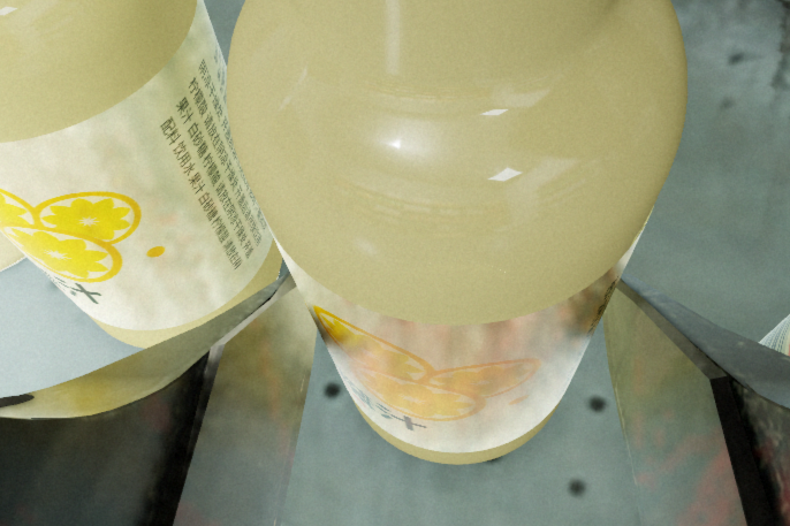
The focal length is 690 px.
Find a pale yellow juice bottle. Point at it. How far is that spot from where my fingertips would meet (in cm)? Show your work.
Where the fingertips would meet: at (454, 269), depth ~ 14.1 cm
Pale yellow juice bottle: at (425, 16), depth ~ 6.4 cm
Forward = object depth - fingertip depth = 6.4 - 14.1 = -7.7 cm
Right of the fingertips ~ -0.6 cm
Down from the fingertips ~ -3.1 cm
Distance = sqrt(forward**2 + right**2 + down**2) = sqrt((-7.7)**2 + (-0.6)**2 + (-3.1)**2) = 8.3 cm
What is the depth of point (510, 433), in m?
0.157
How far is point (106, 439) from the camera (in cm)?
6.8
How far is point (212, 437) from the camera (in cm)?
8.9
